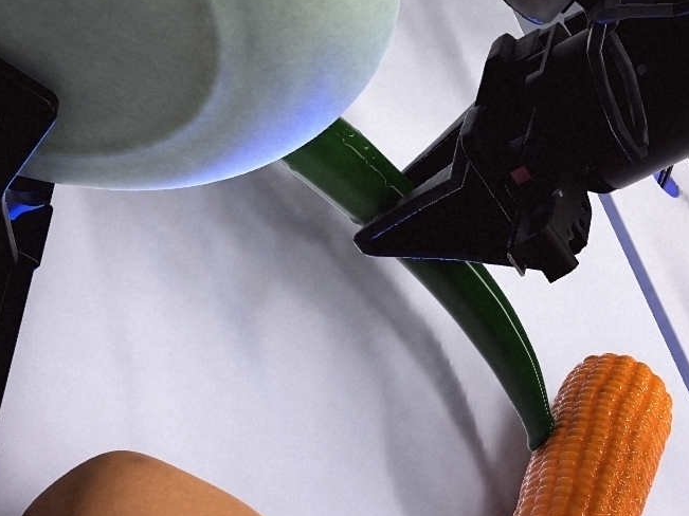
| range to the green vegetable at (491, 312) (centimetres) | 52.2 |
| estimated depth of the spot at pixel (104, 95) (centimetres) | 34.2 |
| camera range to the spot at pixel (11, 318) (centimetres) | 36.8 |
| the corn cob at (620, 438) ↔ the spot at pixel (504, 290) distance (centimetres) | 12.5 |
| camera depth of the corn cob at (620, 438) (centimetres) | 50.1 |
